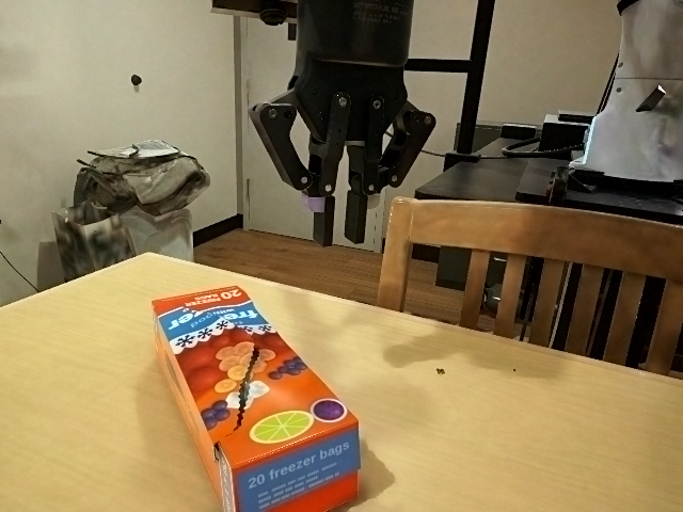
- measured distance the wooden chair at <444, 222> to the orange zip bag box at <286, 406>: 39.7 cm
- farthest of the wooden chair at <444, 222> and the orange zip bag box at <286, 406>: The wooden chair
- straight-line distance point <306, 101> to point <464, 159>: 79.4 cm
